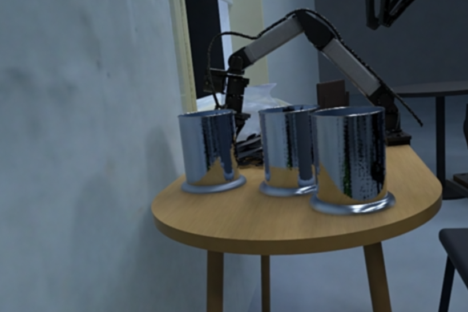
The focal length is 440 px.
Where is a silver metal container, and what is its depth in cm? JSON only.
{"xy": [336, 157], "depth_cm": 74.8}
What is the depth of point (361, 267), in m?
2.148
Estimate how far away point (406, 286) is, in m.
1.931
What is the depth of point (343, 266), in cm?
217.8
